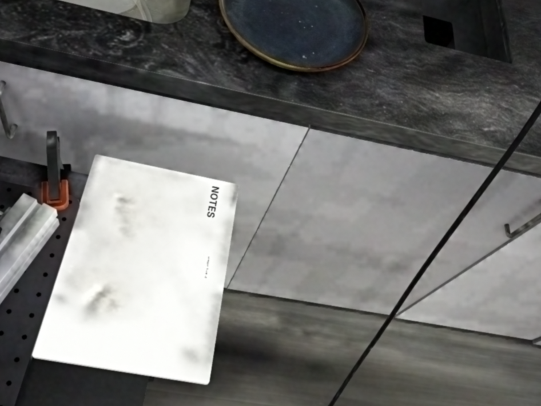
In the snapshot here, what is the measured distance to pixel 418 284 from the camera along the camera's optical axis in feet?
4.123

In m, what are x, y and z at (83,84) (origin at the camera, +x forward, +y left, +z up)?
(0.739, 0.254, 0.161)

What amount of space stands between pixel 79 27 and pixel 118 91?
9.4 cm

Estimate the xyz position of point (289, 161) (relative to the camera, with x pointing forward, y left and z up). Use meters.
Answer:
(0.862, -0.029, 0.066)

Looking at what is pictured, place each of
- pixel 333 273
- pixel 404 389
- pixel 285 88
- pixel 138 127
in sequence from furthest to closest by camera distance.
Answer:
pixel 404 389, pixel 333 273, pixel 138 127, pixel 285 88

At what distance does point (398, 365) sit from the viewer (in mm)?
1513

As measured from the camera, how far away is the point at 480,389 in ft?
5.043

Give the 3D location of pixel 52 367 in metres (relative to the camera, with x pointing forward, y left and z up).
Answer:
(0.622, 0.248, -0.188)

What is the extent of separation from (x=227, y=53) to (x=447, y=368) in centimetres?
118.2

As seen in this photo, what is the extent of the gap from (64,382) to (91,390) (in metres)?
0.032

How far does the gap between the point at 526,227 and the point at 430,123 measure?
11.74 inches

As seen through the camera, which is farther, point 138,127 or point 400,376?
point 400,376

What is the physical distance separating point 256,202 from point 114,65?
384 millimetres

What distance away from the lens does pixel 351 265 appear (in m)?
1.194

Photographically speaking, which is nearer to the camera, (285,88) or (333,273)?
(285,88)

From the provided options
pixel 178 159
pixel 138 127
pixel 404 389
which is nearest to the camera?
pixel 138 127

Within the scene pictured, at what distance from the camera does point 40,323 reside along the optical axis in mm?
629

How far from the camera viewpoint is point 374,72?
2.595ft

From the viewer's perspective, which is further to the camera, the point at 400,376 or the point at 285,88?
the point at 400,376

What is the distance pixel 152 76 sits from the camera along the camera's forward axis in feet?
2.306

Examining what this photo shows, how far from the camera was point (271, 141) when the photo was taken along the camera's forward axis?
0.819 m

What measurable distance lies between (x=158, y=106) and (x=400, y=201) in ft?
1.443

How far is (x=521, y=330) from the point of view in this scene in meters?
1.461
